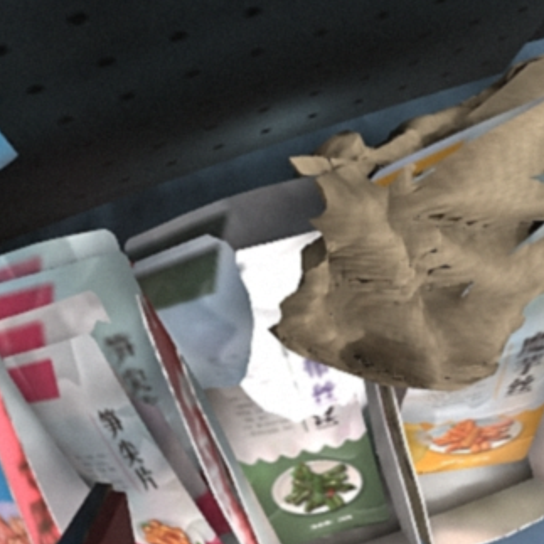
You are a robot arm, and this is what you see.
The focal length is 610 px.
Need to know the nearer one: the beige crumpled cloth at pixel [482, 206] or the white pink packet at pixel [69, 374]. The beige crumpled cloth is closest.
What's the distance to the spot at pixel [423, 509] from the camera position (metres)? It's about 0.238 metres away.
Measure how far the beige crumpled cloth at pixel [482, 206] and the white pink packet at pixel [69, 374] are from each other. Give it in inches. roughly 6.3 inches
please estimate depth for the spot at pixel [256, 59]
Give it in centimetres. 21.9 centimetres from the camera.
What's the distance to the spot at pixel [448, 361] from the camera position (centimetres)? The camera is 16.4 centimetres from the spot at pixel [448, 361].
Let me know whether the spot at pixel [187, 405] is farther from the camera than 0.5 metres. No
